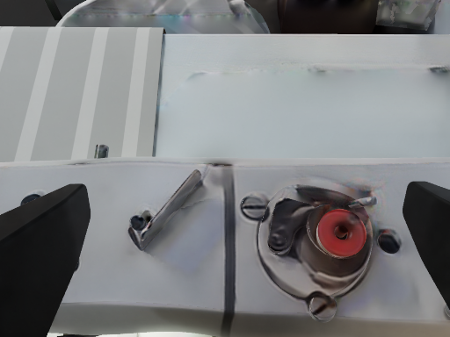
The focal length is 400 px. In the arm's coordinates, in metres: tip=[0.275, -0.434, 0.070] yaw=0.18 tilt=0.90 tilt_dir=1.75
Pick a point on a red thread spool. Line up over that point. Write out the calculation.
Red thread spool: at (359, 231)
Where the gripper would land: (236, 264)
Gap right in the image ≈ 0.052 m
Gap up in the image ≈ 0.010 m
Image right, in the arm's axes = (cos(yaw), sin(yaw)) = (cos(0.18), sin(0.18)) = (0.984, 0.179)
Image up, in the arm's axes = (-sin(yaw), cos(yaw)) = (-0.179, 0.984)
Move = gap right × image right + gap up × image up = 0.052 × (0.984, 0.179) + 0.010 × (-0.179, 0.984) = (0.049, 0.019) m
Goal = tip + move = (0.275, -0.434) + (0.049, 0.019) = (0.324, -0.415) m
Distance to move = √(0.049² + 0.019²) = 0.053 m
Already lined up (within 0.02 m)? 0.053 ≥ 0.02, so no
